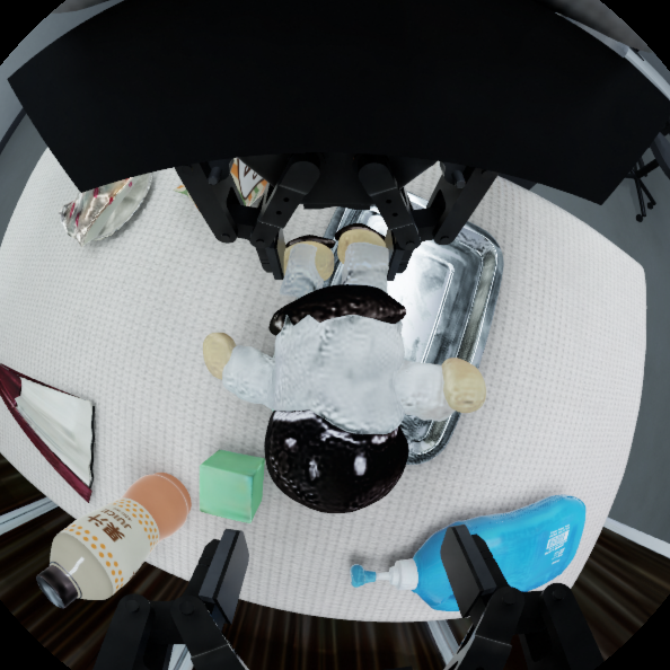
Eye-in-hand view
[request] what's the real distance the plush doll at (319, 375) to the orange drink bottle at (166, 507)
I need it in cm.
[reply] Best guess: 22.5 cm.
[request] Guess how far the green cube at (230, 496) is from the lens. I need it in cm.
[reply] Its depth is about 21.6 cm.
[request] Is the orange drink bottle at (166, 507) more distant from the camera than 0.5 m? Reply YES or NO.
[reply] NO
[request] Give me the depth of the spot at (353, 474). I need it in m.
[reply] About 0.137 m.
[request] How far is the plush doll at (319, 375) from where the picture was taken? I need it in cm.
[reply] It's about 13.8 cm away.
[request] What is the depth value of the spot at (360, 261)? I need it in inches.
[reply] Roughly 6.6 in.
